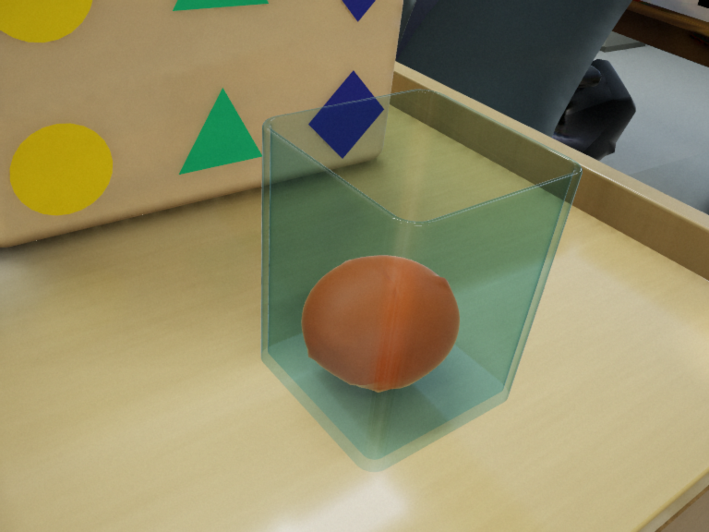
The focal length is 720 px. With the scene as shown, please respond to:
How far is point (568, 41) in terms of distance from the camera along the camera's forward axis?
34.88 inches

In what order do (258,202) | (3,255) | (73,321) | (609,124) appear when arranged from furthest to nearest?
(609,124) → (258,202) → (3,255) → (73,321)

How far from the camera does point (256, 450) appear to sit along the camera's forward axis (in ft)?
0.619

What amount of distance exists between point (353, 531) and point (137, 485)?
2.13 inches

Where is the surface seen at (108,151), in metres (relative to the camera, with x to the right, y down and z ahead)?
(-0.086, -0.040, 0.250)

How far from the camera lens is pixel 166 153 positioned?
26.5 cm

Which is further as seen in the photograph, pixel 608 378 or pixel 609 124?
pixel 609 124

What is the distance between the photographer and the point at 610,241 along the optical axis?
299 mm

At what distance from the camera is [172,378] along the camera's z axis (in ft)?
0.681

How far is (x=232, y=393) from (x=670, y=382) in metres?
0.137

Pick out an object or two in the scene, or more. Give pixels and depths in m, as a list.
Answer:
- translucent green container [417,258]: 0.147 m

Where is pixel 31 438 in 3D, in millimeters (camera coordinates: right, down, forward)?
(-83, 44, 185)

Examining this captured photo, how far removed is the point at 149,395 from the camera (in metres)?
0.201

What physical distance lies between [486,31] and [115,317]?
2.194 ft

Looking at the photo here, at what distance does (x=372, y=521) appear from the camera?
0.174m

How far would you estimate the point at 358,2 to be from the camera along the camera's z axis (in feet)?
0.924

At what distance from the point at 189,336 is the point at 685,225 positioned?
0.195 m

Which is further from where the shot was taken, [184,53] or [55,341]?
[184,53]
